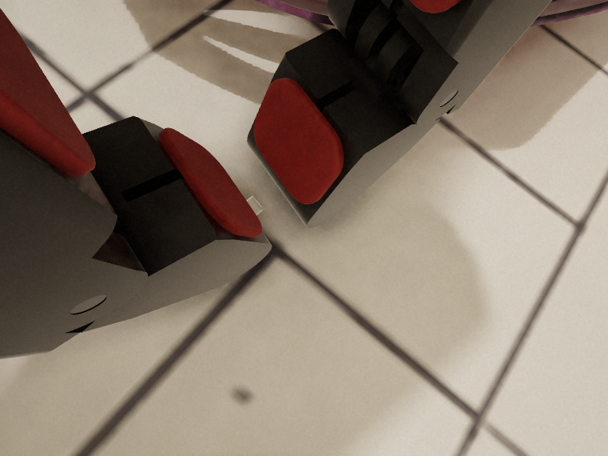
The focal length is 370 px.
> Looking at this photo, what's the depth of the surface at 514,245 in metres? Return JSON.
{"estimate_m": 0.154}
> Who's farther from the camera here, the surface at 348,344 or the surface at 419,79? Return JSON.
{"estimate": "surface at 348,344"}
> Give me the depth of the surface at 104,31. Measure in metres. Return JSON.
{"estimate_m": 0.171}
> Guess how far the surface at 133,46 is from the lens. Measure in metres. Return JSON.
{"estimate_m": 0.170}
> Need depth of the surface at 150,242 from the camera. Measure in metres. Return JSON.
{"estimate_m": 0.084}
> What depth does the camera see the surface at 317,25 at in metres? Return JSON.
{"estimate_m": 0.183}
